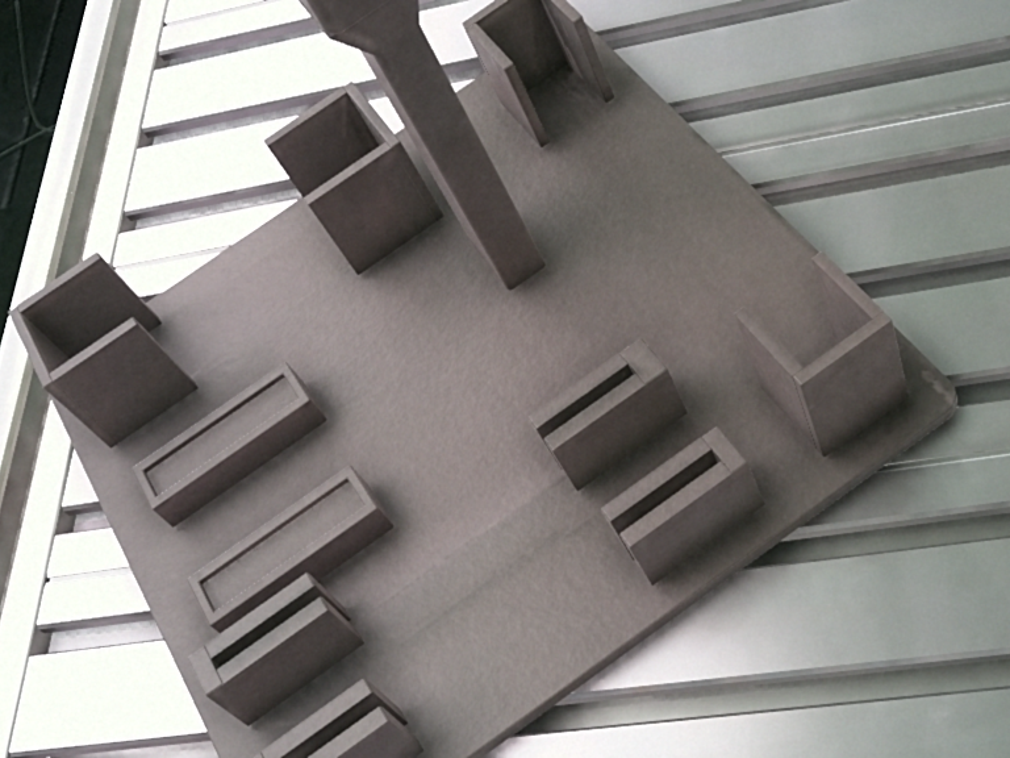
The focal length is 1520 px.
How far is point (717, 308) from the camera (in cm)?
44.7
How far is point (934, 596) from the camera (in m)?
0.39
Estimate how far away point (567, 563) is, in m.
0.42
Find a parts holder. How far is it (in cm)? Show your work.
Location: (539, 340)
Opposite edges: (130, 567), (710, 146)
Size in the image = sqrt((710 - 130)^2 + (567 - 146)^2) = 717 px
True size: about 22.1 cm
Distance = focal length * true size / size in the image = 1520 * 22.1 / 717 = 46.9 cm
